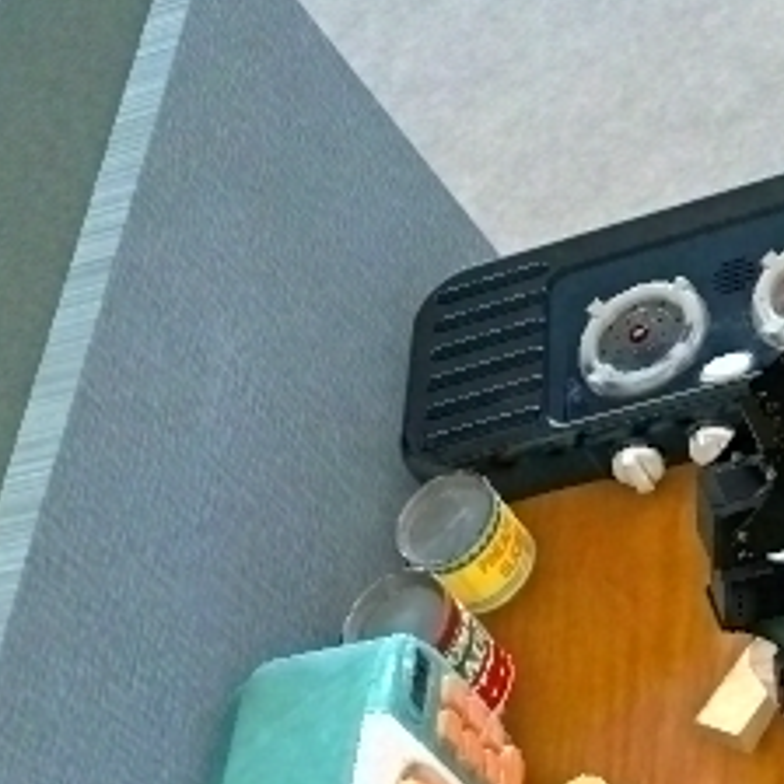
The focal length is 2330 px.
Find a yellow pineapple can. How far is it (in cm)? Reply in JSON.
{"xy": [491, 565], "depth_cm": 135.1}
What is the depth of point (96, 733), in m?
1.112
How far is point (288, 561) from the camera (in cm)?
130.7
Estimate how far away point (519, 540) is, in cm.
137.0
